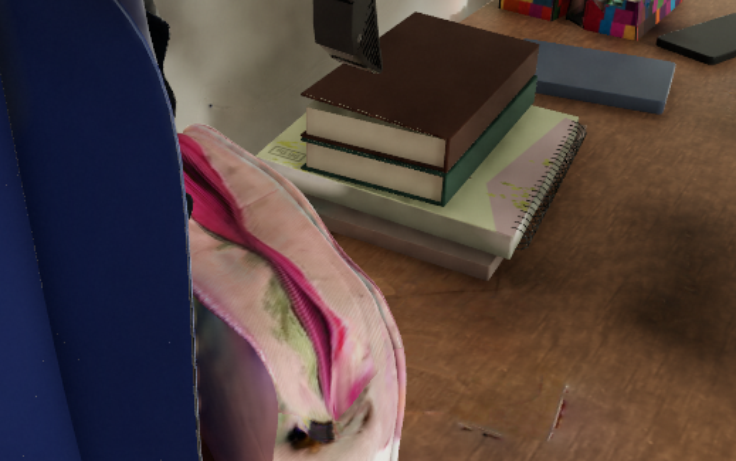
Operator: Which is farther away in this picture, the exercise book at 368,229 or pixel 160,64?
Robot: The exercise book at 368,229.
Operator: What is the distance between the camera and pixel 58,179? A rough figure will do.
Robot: 30 centimeters.
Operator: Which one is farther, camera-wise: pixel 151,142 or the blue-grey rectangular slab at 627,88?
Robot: The blue-grey rectangular slab at 627,88.
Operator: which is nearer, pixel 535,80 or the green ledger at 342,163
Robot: The green ledger at 342,163.
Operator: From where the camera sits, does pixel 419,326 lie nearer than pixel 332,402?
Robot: No.
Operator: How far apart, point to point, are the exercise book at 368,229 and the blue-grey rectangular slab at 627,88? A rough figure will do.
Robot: 34 centimeters.
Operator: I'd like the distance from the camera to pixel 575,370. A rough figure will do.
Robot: 53 centimeters.
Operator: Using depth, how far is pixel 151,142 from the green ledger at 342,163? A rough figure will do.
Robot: 35 centimeters.
